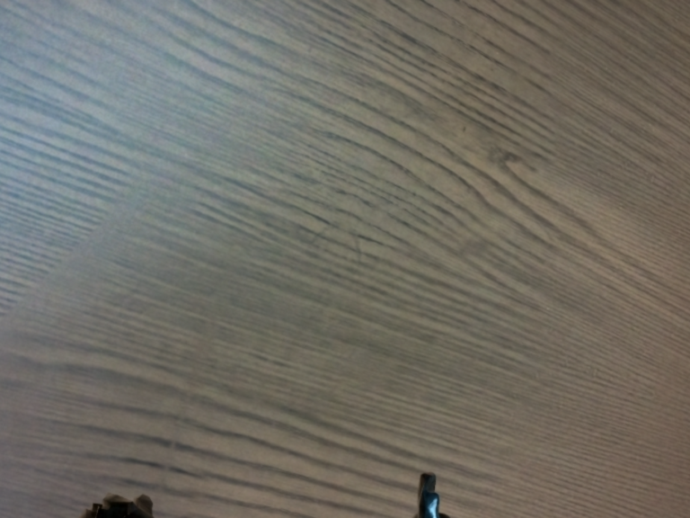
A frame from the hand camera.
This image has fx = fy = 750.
Input: When you look at this picture and think about how far things are from the camera, which would you say is nearer, pixel (182, 142) or pixel (529, 67)?
Output: Looks like pixel (182, 142).
Input: Tell me the distance between the camera and pixel (156, 109).
Output: Pixel (156, 109) sits about 32.4 centimetres away.
Input: Could you estimate how far pixel (526, 349) is from the camera?
Output: Its depth is about 41.6 centimetres.
Input: Compared with pixel (654, 257), is pixel (308, 230) farther from the camera?
Output: no
